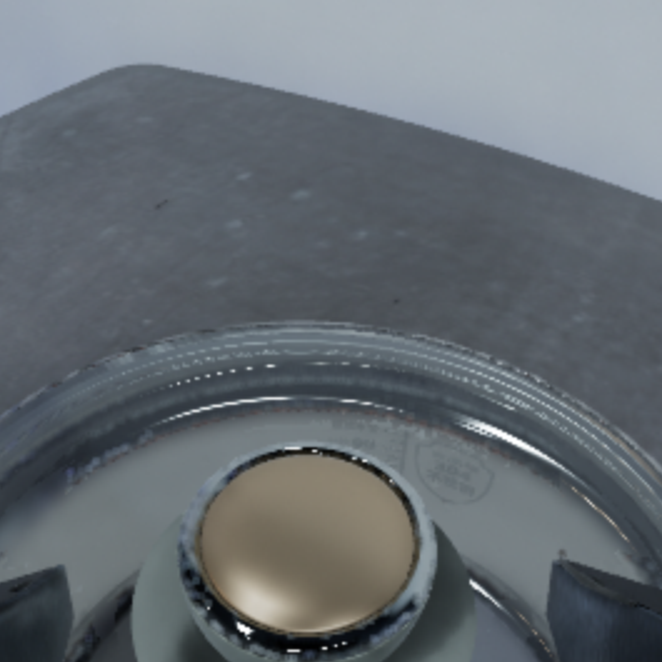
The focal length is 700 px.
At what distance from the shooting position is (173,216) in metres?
0.56

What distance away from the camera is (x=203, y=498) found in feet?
0.39

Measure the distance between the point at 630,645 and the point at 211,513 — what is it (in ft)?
0.24

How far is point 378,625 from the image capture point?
10.2cm

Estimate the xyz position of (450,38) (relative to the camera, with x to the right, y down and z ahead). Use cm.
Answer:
(11.9, -28.7, 63.6)

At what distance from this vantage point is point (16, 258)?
512 millimetres

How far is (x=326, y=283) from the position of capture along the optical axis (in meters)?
0.49

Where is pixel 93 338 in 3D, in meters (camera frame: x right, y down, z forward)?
(-0.156, 0.005, 0.440)

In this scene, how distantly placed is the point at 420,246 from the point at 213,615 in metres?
0.45

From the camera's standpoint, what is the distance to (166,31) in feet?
2.72

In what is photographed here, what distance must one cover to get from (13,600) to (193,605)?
3.6 cm

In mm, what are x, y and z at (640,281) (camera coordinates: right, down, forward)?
(239, -38, 500)

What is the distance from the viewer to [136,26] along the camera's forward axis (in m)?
0.85

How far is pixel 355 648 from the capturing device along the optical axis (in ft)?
0.33

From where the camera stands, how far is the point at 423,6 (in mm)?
630
